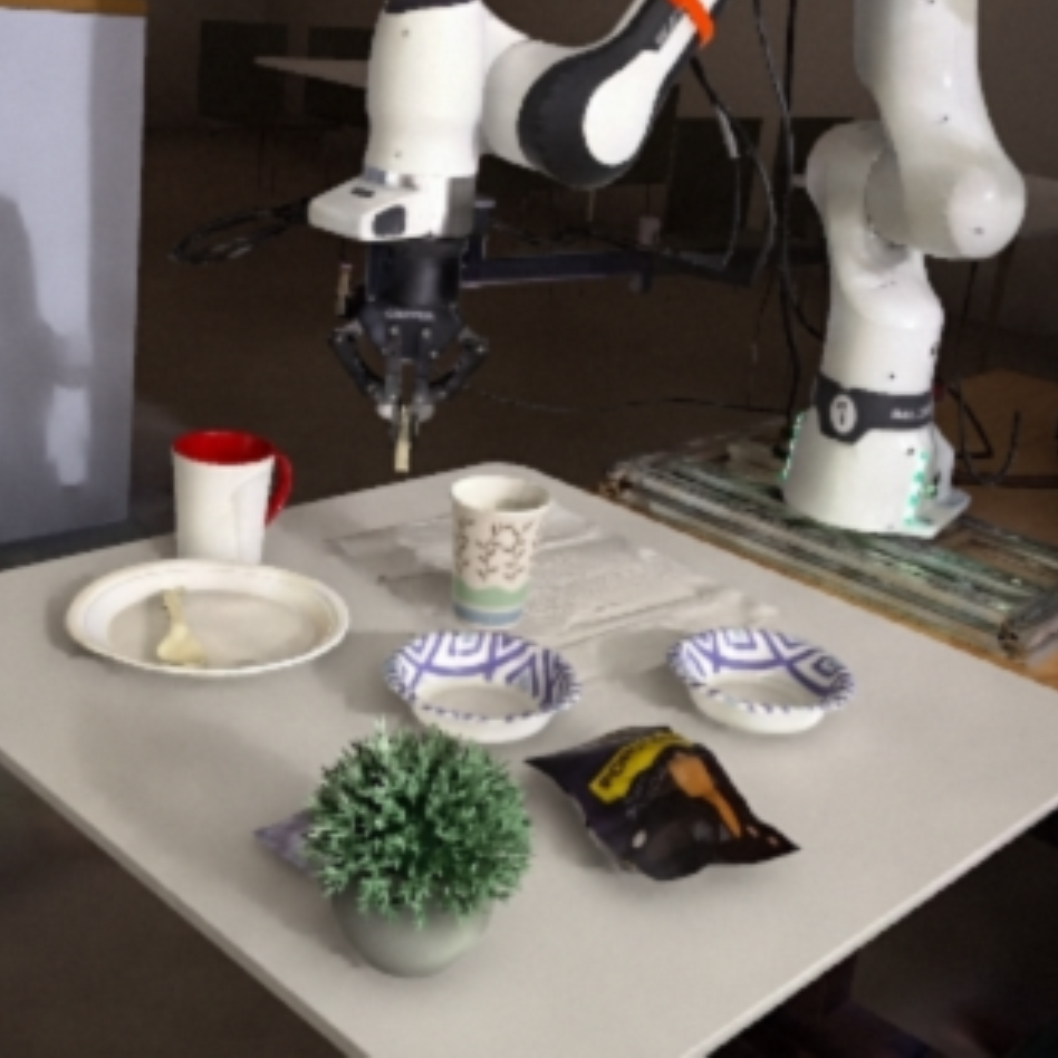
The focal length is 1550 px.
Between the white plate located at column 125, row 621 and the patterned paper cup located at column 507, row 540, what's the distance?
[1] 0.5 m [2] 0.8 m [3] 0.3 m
[3] 0.3 m
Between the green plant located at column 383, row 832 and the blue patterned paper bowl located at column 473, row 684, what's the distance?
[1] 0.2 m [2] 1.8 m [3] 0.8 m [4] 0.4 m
[4] 0.4 m
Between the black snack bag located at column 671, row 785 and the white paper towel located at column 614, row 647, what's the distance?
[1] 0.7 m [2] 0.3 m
[2] 0.3 m
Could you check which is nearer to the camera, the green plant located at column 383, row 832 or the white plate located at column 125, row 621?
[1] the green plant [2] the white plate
[1] the green plant
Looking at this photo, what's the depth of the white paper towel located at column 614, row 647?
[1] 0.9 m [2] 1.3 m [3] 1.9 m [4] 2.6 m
[2] 1.3 m
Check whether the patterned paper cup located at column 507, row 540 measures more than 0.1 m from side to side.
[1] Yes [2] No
[2] No
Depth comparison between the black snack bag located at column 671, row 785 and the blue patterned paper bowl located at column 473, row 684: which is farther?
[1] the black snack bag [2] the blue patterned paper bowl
[2] the blue patterned paper bowl
